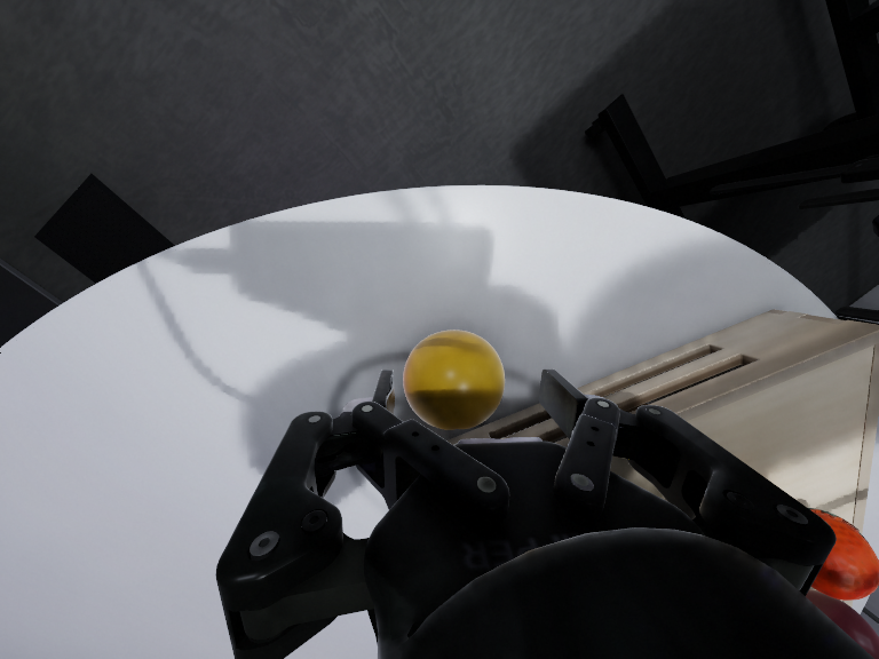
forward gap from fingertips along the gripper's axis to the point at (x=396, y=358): 0.020 meters
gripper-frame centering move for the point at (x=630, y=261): 0.116 meters to the right and 0.066 meters up
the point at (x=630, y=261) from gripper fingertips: 0.136 meters
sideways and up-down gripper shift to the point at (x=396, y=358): 0.043 meters to the left and 0.003 meters up
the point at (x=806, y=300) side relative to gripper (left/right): right
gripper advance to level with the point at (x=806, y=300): 0.031 meters
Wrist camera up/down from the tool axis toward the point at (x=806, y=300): up
